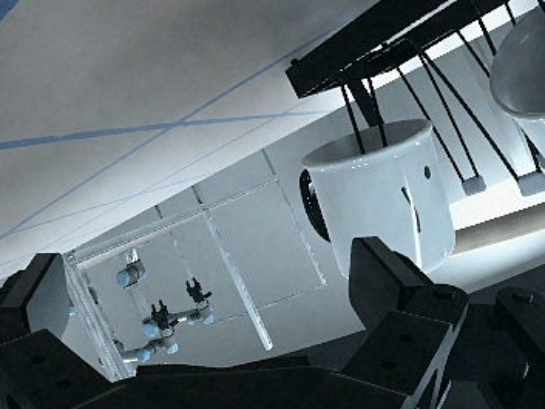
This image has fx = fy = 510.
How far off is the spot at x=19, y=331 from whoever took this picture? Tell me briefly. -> 9.1 cm, roughly.
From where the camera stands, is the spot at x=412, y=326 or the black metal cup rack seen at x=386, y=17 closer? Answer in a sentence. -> That's the spot at x=412, y=326.
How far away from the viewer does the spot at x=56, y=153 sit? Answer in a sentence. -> I'd estimate 29.1 cm.
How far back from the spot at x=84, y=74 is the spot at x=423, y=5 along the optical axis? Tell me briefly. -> 6.8 cm farther.
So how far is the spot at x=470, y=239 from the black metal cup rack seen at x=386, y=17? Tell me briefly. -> Looks like 18.1 cm.
